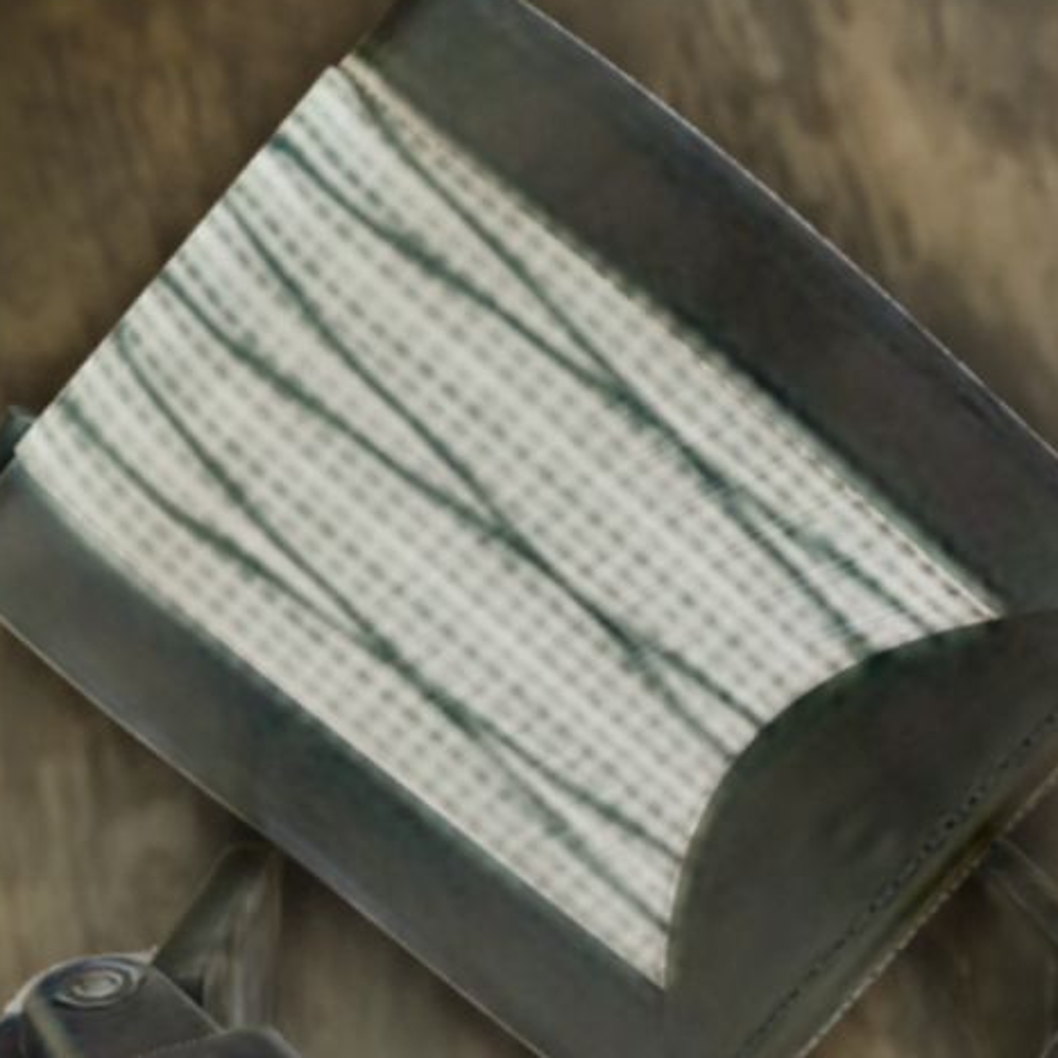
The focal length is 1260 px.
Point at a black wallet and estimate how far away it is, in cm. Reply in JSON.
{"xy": [603, 386], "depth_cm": 12.9}
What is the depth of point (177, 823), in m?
0.158
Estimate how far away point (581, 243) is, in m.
0.129
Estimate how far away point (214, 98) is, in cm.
16.0
